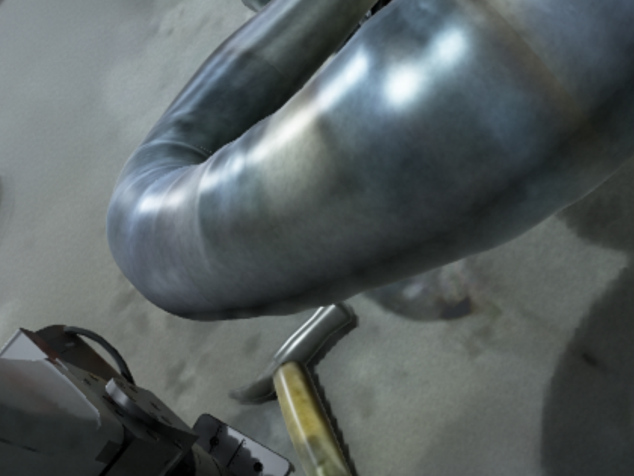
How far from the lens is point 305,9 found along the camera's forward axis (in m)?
0.593

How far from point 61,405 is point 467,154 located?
0.213 meters

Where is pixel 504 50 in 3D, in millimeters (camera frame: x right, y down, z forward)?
(57, -57, 401)

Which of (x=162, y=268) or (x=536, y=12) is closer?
(x=536, y=12)

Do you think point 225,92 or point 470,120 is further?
point 225,92

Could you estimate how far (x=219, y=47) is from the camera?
1.994 feet

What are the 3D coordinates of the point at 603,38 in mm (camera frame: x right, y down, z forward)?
(87, -61, 401)

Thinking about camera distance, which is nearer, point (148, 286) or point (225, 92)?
point (148, 286)

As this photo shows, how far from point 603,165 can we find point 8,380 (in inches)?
9.60

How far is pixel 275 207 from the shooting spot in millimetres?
443

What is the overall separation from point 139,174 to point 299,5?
11.9 cm

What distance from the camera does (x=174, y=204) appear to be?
48.7 centimetres

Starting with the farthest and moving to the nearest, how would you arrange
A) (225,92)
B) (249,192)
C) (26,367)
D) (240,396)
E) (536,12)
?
(240,396)
(225,92)
(26,367)
(249,192)
(536,12)

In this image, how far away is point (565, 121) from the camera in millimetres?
405

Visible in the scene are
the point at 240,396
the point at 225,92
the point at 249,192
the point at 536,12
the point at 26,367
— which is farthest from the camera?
the point at 240,396

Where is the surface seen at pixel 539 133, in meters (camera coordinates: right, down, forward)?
(0.069, -0.032, 0.404)

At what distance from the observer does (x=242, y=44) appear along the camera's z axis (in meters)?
0.596

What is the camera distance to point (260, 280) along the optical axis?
45.9 cm

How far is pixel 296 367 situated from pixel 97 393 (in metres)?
0.391

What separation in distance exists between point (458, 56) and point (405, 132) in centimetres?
2.8

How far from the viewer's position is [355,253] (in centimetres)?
43.5

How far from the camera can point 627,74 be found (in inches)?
15.98

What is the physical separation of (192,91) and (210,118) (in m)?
0.027
